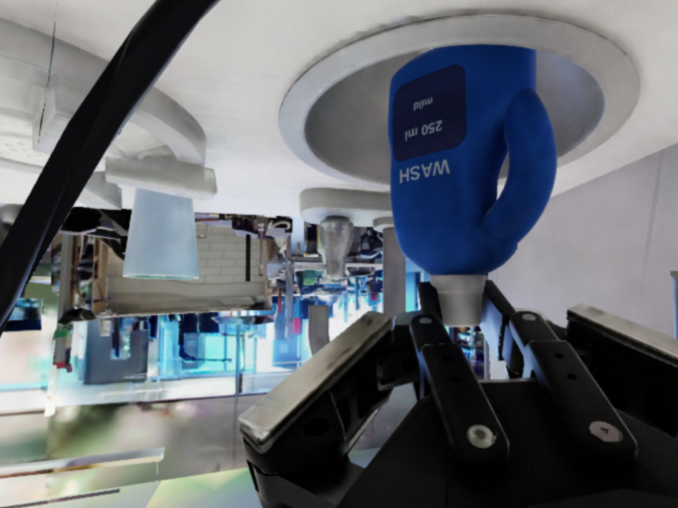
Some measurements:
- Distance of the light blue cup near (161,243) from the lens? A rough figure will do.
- 27 cm
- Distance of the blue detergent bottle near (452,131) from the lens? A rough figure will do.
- 15 cm
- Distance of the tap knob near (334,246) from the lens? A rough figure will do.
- 28 cm
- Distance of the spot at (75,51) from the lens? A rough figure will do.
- 14 cm
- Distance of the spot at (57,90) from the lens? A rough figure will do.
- 13 cm
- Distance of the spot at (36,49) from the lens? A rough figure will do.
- 13 cm
